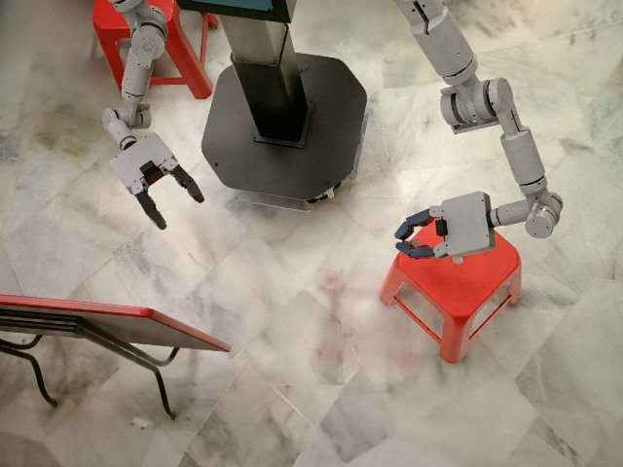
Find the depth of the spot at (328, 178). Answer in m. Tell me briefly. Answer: Close to 2.74 meters.
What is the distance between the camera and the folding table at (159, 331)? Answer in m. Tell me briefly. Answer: Its depth is about 2.08 meters.
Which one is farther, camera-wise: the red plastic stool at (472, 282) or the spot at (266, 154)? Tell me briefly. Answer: The spot at (266, 154) is farther.
